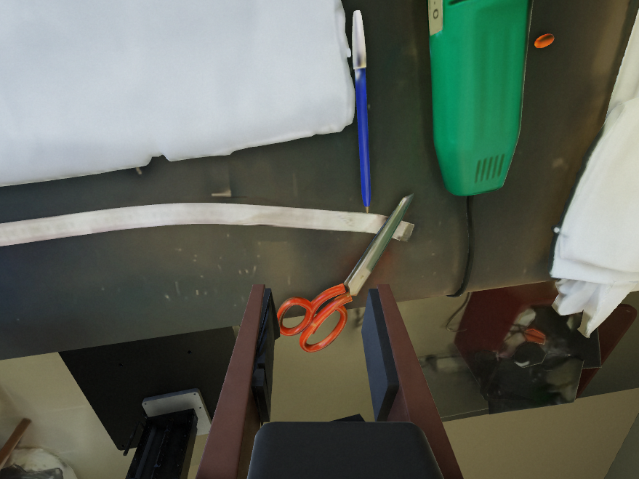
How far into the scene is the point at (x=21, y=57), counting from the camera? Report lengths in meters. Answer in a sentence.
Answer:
Looking through the camera, the point at (x=21, y=57) is about 0.203 m away.
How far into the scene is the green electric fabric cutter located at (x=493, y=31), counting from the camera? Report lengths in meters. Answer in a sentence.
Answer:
Looking through the camera, the green electric fabric cutter located at (x=493, y=31) is about 0.214 m away.
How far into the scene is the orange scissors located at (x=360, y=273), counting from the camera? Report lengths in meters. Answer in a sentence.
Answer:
Looking through the camera, the orange scissors located at (x=360, y=273) is about 0.312 m away.
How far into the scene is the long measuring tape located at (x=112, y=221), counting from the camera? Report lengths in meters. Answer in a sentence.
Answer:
Looking through the camera, the long measuring tape located at (x=112, y=221) is about 0.263 m away.
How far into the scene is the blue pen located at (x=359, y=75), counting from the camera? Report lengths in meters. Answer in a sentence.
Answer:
Looking through the camera, the blue pen located at (x=359, y=75) is about 0.247 m away.
